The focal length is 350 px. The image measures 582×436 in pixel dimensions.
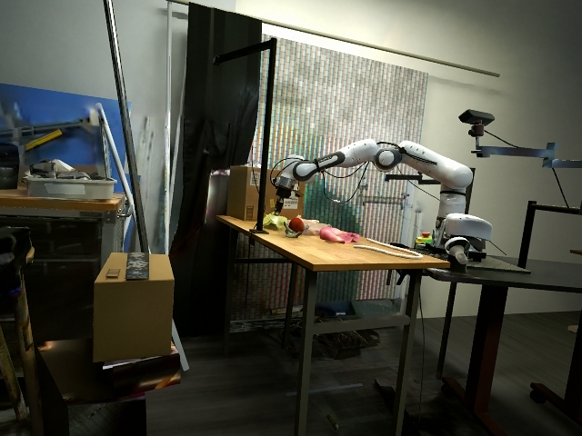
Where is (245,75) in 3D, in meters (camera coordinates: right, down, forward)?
(-0.301, -0.945, 2.338)

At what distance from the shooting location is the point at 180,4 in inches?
88.71

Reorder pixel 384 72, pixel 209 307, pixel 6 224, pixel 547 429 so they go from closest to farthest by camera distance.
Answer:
pixel 6 224 → pixel 547 429 → pixel 209 307 → pixel 384 72

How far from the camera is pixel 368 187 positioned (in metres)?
2.908

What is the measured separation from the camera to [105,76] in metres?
2.151

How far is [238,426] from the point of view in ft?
5.290

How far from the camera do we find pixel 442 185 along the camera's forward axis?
5.676ft

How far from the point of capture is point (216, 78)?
2.252 m

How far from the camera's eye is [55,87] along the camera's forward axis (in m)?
2.064

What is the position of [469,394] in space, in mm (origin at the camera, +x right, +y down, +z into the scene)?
(885, 879, 1810)

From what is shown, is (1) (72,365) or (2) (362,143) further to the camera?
(2) (362,143)

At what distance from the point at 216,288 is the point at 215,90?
1.314m

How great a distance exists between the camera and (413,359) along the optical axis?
2475 mm

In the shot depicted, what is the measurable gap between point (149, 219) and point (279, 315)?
120.2cm

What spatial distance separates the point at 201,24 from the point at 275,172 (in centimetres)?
103.7

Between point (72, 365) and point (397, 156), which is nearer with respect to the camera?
point (72, 365)

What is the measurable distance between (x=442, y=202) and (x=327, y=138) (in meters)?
1.232
